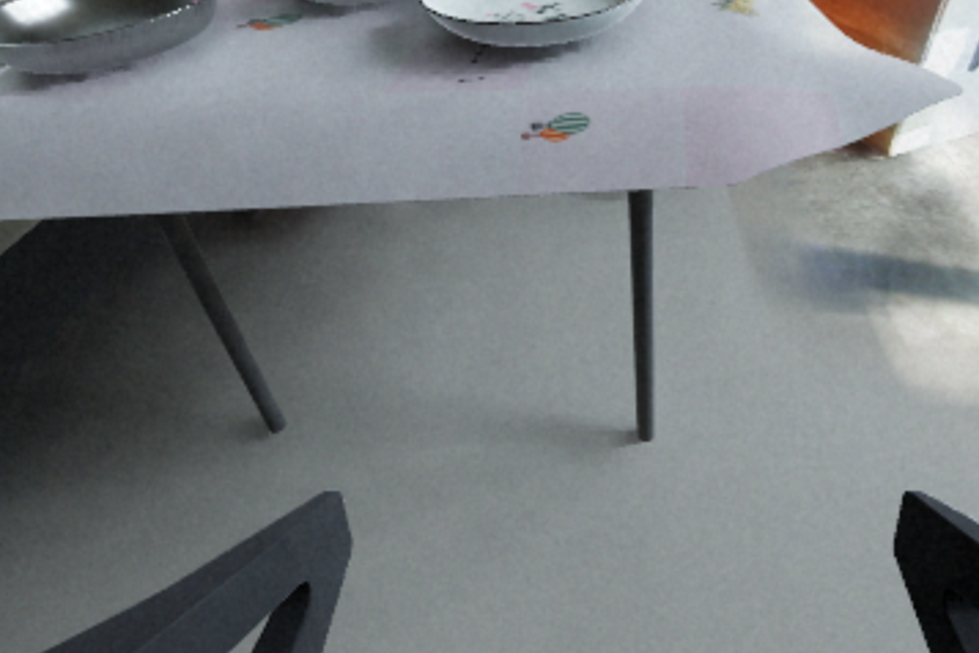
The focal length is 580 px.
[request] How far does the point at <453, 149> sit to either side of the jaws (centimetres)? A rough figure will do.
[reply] left 9 centimetres
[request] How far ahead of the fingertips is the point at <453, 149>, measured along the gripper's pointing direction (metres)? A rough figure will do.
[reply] 0.26 metres
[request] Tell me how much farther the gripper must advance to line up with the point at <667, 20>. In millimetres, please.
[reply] 408 millimetres
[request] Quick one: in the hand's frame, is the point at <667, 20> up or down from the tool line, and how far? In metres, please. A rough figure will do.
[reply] up 0.09 metres
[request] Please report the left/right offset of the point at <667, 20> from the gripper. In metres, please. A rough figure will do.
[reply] right 0.05 metres
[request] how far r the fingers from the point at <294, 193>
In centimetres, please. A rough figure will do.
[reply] 31 centimetres
